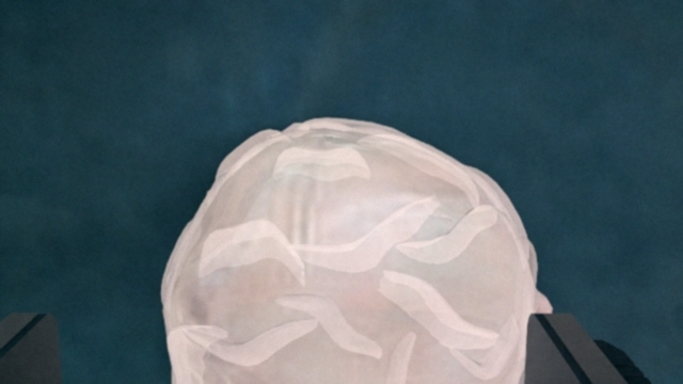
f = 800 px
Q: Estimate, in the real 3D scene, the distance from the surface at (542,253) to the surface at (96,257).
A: roughly 175mm
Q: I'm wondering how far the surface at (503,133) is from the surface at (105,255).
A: roughly 162mm
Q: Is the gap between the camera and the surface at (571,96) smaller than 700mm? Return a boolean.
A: true
